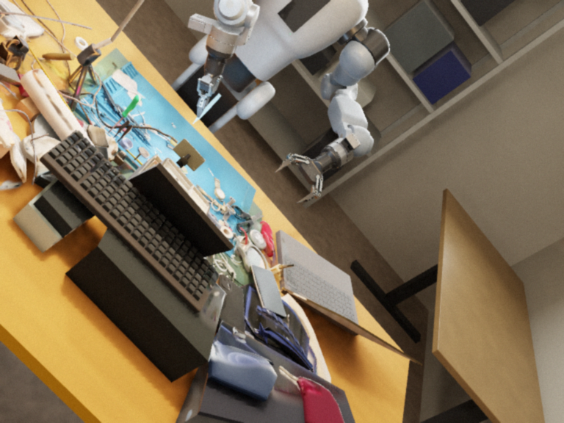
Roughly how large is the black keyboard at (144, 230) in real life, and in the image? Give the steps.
True span ≈ 41.8 cm
Edge pixels: (58, 144), (209, 295)
Span in pixels = √((209 − 58)² + (295 − 144)²) = 214 px
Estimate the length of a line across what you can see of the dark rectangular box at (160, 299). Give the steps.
True span ≈ 29.9 cm
Edge pixels: (101, 238), (210, 350)
Span in pixels = √((210 − 101)² + (350 − 238)²) = 156 px
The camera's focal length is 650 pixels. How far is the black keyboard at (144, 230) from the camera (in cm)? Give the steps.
Distance = focal length × true span / span in pixels = 650 × 41.8 / 214 = 127.0 cm
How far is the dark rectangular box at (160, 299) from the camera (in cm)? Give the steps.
Distance = focal length × true span / span in pixels = 650 × 29.9 / 156 = 124.6 cm
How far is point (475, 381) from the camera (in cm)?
248.5
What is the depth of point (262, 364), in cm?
135.5
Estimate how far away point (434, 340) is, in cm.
245.2
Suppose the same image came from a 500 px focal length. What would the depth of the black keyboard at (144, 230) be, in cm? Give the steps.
Distance = focal length × true span / span in pixels = 500 × 41.8 / 214 = 97.7 cm
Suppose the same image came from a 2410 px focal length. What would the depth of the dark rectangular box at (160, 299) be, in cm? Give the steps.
Distance = focal length × true span / span in pixels = 2410 × 29.9 / 156 = 461.9 cm
